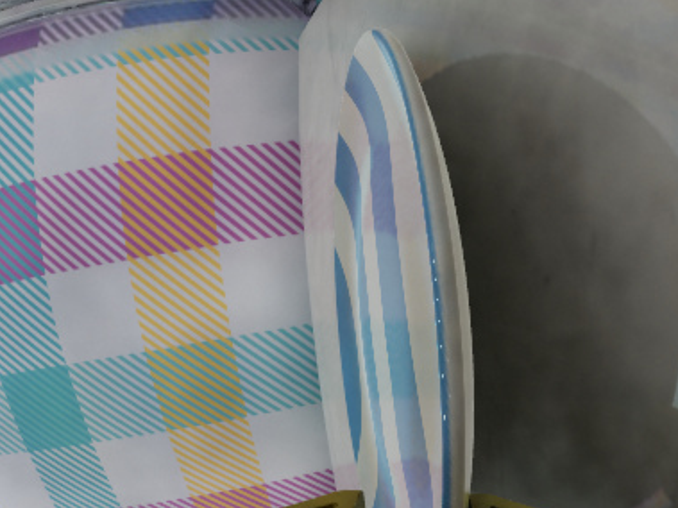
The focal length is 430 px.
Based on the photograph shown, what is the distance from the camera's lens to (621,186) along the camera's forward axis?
68mm

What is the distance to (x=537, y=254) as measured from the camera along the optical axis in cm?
9.4

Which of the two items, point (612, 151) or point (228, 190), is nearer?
point (612, 151)

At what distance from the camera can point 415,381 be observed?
3.98 inches

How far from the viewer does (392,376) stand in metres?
0.130

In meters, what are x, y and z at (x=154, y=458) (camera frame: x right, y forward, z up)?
(-0.205, 0.389, -0.204)

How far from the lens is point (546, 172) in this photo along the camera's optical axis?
0.089m

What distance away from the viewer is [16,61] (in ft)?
1.007

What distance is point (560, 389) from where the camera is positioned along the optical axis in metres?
0.088

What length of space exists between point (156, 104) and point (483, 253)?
13.58 inches

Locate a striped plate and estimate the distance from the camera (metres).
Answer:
(403, 390), 0.114 metres

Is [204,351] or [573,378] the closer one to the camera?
[573,378]

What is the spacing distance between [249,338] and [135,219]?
0.157 metres

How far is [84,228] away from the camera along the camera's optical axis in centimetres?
35.0

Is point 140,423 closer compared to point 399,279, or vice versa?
point 399,279

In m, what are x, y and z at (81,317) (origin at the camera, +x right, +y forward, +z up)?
(-0.249, 0.357, -0.050)

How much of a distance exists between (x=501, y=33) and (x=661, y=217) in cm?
6.6

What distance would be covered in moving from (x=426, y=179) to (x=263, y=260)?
0.347m
